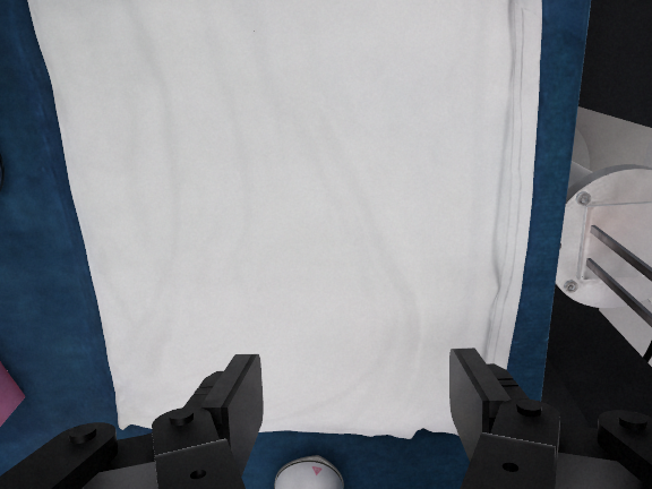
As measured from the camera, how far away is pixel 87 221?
0.433 meters

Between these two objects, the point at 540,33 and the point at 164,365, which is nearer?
the point at 540,33

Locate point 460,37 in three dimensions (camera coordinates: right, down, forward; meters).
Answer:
(0.098, -0.150, 0.364)

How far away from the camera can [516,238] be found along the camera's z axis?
1.416ft

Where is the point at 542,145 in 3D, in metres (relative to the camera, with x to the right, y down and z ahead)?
(0.175, -0.080, 0.402)

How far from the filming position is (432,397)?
48.6 cm

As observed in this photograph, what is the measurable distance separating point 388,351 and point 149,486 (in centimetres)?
38.5

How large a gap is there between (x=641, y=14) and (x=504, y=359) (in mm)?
365

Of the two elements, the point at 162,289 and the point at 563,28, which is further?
the point at 162,289

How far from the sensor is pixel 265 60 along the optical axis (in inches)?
14.92

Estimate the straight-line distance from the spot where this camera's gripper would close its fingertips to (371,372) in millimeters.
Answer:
341

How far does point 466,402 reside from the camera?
0.128 meters

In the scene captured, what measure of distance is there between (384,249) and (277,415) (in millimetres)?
203

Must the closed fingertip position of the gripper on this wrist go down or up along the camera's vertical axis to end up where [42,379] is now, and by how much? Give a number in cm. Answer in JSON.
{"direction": "down", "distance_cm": 9.1}

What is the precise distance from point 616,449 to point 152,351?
1.453 ft

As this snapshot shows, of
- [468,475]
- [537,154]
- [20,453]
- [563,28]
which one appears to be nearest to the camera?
[468,475]

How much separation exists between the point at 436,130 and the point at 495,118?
0.152ft

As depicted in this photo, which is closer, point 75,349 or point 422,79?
point 422,79

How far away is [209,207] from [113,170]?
0.081 metres

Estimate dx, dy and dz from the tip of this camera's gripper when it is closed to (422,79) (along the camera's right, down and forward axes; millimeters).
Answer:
(64, -166, 228)

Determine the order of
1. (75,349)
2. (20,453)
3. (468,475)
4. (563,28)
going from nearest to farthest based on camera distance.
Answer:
(468,475)
(563,28)
(75,349)
(20,453)

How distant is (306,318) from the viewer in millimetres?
462

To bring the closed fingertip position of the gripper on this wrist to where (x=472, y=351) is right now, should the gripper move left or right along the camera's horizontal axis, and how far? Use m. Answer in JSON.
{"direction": "right", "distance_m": 0.033}

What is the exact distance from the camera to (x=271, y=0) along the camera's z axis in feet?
1.193

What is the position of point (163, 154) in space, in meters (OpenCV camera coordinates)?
(-0.129, -0.072, 0.407)

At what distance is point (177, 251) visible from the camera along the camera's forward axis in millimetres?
436

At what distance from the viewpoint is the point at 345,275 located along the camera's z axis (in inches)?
17.42
